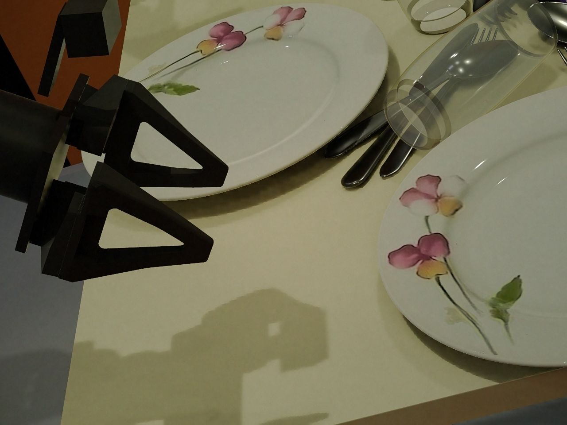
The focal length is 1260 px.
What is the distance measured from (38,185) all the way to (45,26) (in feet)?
5.98

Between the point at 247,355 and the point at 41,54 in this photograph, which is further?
the point at 41,54

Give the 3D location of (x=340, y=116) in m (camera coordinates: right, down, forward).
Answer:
(0.044, -0.074, 0.973)

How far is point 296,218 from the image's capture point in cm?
92.8

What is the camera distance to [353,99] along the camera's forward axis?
98.6 centimetres

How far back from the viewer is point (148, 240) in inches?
38.18

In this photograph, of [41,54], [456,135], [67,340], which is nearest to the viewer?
[456,135]

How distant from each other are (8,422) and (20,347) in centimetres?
18.5

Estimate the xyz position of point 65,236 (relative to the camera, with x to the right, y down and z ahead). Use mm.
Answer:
(-115, 13, 661)

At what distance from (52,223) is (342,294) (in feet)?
0.76

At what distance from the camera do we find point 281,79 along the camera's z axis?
1072 millimetres

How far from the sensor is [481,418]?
68.85 inches

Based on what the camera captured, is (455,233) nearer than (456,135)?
Yes

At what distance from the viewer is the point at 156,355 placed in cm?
86.0

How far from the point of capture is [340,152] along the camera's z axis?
3.181ft

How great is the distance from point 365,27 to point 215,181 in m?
0.35

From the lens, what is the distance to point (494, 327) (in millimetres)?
744

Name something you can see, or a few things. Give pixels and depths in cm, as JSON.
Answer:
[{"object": "metal utensil", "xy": [401, 155], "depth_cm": 94.0}]
